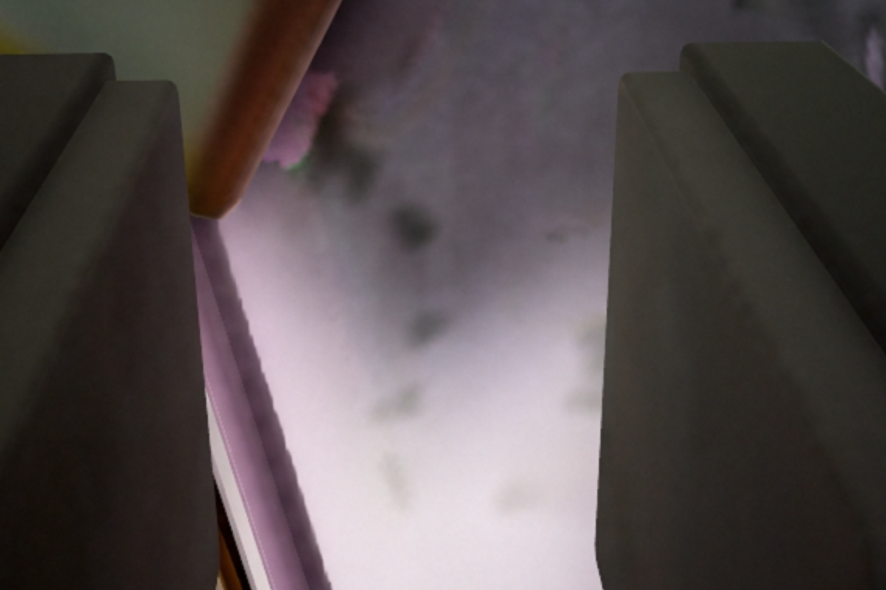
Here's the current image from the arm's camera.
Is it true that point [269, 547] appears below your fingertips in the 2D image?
Yep.
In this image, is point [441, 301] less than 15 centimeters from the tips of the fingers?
Yep.
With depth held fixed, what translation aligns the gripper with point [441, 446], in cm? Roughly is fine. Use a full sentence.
In the plane perpendicular to the gripper's axis, the tool must move to align with point [441, 446] by 0 centimeters right and 4 centimeters down.
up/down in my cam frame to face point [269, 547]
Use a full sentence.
In this camera frame, the fingers aim at point [269, 547] once they move down.
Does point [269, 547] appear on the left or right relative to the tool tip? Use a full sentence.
Point [269, 547] is positioned to the gripper's left.
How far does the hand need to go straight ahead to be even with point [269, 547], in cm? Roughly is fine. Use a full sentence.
The approach depth from the fingertips to point [269, 547] is about 5 centimeters.
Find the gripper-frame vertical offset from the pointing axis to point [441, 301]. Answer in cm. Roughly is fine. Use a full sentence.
The up/down offset of point [441, 301] from the tool axis, in the gripper's frame, is 3 centimeters down.
